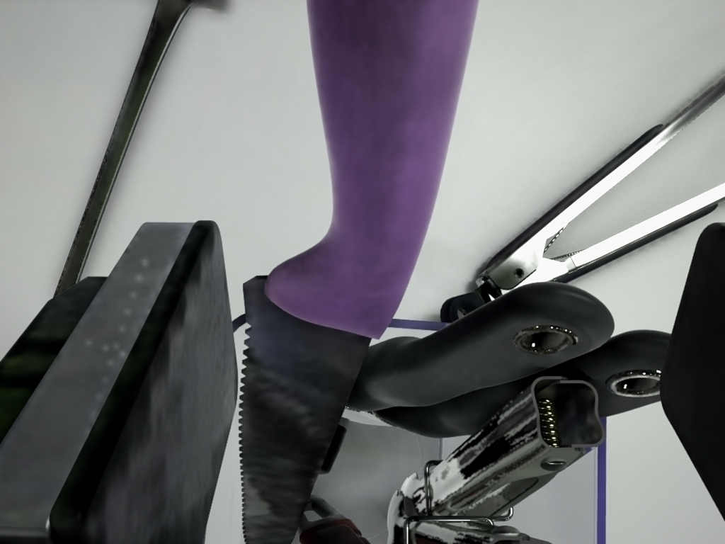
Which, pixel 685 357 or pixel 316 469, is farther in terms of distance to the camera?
pixel 316 469

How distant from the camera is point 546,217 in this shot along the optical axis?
34.9cm

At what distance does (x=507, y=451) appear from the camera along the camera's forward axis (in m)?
0.167

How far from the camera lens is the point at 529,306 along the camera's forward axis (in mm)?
142

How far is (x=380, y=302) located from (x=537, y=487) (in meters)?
0.074

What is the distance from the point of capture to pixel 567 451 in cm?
15.0

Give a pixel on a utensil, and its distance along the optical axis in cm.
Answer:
[406,87], 10.8 cm

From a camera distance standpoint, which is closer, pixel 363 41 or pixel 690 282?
pixel 690 282

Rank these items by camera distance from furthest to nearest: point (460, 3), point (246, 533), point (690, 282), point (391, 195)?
point (246, 533) → point (391, 195) → point (460, 3) → point (690, 282)

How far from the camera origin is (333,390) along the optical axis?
20.4 centimetres

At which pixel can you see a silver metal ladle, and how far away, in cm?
(171, 18), 35.7 cm

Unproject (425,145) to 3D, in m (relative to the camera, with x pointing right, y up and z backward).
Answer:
(0.011, 0.022, -0.119)

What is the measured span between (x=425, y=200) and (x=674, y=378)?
6.9 cm

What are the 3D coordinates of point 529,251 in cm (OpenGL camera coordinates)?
(8.3, 1.0, -34.5)

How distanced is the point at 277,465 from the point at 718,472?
197 millimetres

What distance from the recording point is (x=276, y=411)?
0.211m

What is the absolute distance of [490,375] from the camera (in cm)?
17.1

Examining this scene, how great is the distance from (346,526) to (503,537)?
0.550 ft

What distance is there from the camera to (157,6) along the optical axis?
1.179ft
